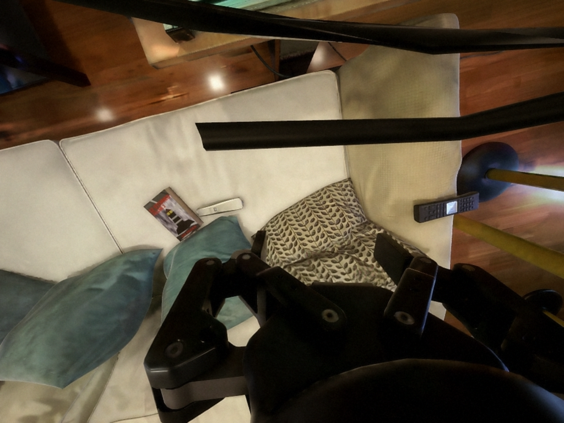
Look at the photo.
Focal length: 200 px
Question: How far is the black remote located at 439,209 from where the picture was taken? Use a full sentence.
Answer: The distance from the camera to the black remote located at 439,209 is 50.8 centimeters.

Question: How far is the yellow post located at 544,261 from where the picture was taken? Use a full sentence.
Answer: The distance from the camera to the yellow post located at 544,261 is 57.8 centimeters.

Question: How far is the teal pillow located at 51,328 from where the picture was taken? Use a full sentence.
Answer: The distance from the camera to the teal pillow located at 51,328 is 55.2 centimeters.

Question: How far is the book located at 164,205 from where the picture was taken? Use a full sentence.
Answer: The distance from the camera to the book located at 164,205 is 67.0 centimeters.

